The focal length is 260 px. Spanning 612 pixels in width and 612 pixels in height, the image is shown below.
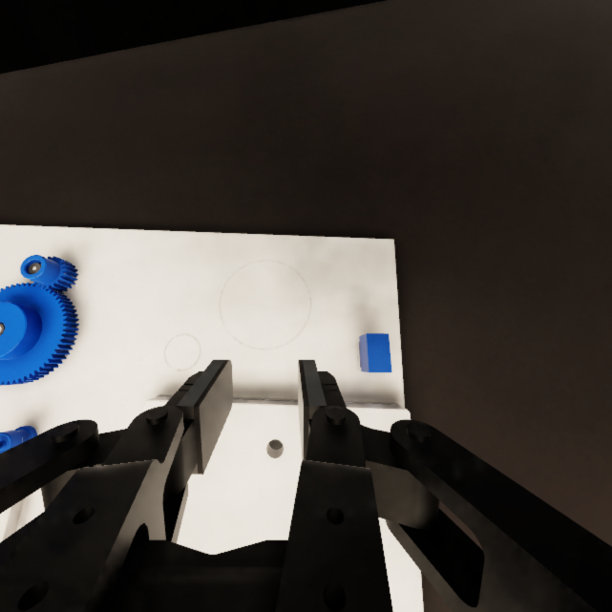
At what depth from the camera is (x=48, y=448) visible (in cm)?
5.5

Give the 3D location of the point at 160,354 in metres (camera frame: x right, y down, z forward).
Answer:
(-0.093, 0.031, 0.163)

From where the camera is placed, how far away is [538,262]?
0.662 feet

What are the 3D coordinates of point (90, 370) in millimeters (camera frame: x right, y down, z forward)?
(-136, 40, 159)

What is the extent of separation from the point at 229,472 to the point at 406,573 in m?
0.100

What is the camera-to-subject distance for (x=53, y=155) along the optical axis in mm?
196

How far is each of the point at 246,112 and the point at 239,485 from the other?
0.890 feet

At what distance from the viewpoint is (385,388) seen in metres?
0.169

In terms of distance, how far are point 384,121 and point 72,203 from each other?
0.851 ft

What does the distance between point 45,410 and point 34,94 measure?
0.264 m

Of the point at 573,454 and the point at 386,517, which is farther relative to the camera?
the point at 573,454

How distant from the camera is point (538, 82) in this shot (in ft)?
0.789

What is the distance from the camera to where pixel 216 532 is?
0.135 m

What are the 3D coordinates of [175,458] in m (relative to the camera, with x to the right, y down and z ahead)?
(-0.033, 0.038, 0.065)

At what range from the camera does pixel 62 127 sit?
20.2 cm

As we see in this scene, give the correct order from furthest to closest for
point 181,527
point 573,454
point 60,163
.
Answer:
1. point 60,163
2. point 573,454
3. point 181,527

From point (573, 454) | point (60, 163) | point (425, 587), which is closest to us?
point (425, 587)

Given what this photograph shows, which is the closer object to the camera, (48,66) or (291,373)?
(291,373)

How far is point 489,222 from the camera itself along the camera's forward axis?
20.6cm

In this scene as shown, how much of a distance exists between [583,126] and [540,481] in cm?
28.2

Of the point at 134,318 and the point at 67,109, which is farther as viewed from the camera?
the point at 67,109

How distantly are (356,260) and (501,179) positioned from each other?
0.142m

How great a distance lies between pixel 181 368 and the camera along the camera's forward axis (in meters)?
0.163
